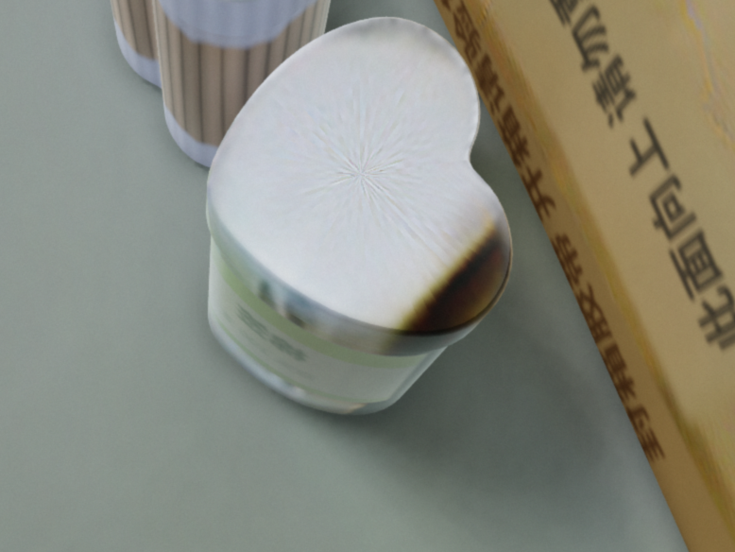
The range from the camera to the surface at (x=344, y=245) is 16.4 centimeters.
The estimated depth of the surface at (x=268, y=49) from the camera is 19.5 centimeters.
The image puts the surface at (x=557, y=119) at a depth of 22.9 centimeters.
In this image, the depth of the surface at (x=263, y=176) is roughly 16.5 centimeters.
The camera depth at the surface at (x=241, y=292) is 18.4 centimeters.
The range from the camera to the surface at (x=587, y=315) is 24.4 centimeters.
